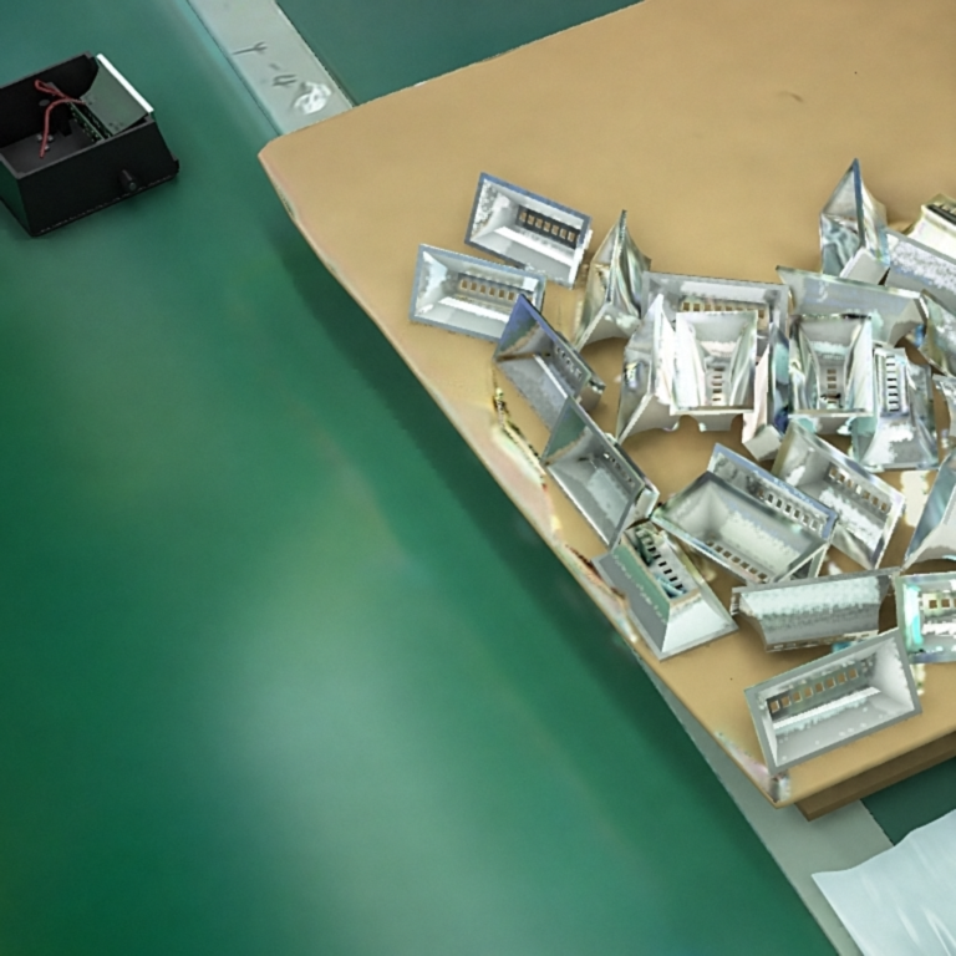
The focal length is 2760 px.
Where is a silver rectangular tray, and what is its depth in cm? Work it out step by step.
Pixel: (442, 285)
Endpoints: (466, 334), (485, 260)
Apparent size = sqrt((485 - 466)^2 + (334 - 260)^2) = 76 px
Real size: about 3.4 cm
Distance = focal length * real size / apparent size = 2760 * 3.4 / 76 = 123.5 cm
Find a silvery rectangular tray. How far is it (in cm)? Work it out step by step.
Pixel: (889, 667)
Endpoints: (756, 732), (911, 669)
Apparent size = sqrt((911 - 756)^2 + (732 - 669)^2) = 167 px
Real size: about 6.3 cm
Distance = focal length * real size / apparent size = 2760 * 6.3 / 167 = 104.1 cm
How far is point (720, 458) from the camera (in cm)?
109.4
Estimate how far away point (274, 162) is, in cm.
132.0
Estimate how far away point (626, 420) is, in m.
1.150
